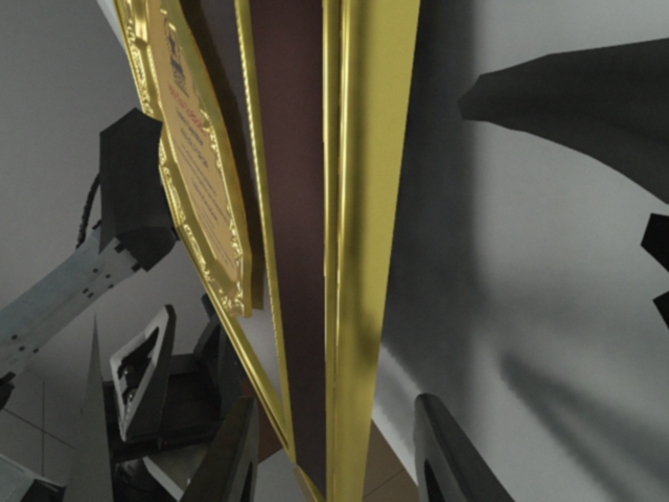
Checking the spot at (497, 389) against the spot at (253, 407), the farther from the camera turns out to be the spot at (497, 389).
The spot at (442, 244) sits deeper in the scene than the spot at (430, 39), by 36 millimetres.
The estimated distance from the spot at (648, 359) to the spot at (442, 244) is 50 millimetres.
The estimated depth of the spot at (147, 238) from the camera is 521 millimetres.
